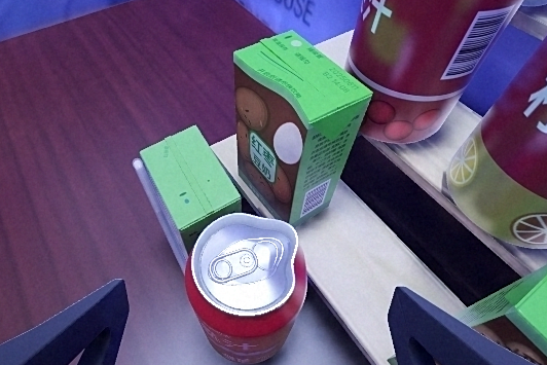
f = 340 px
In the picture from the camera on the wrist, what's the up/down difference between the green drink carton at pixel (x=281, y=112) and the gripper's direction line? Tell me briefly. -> About 3.8 cm up.
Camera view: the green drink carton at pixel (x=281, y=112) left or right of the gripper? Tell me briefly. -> That's right.
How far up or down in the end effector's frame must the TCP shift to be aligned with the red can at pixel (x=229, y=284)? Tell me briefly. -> Move the gripper 3.2 cm down.
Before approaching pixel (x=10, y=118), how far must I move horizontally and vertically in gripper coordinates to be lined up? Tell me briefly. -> Move 28.0 cm left and 2.1 cm down.
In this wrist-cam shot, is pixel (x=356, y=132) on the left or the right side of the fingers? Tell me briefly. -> Going by the photo, right.
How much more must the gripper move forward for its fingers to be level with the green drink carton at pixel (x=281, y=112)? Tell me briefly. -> That'd be 9.0 cm.
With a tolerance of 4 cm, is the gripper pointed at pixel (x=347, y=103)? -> Nope
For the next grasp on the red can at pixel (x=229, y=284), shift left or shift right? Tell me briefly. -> Confirmed: left.
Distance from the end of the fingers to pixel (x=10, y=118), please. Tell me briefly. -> About 40.1 cm.
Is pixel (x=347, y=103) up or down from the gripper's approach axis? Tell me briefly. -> It's up in the gripper's frame.
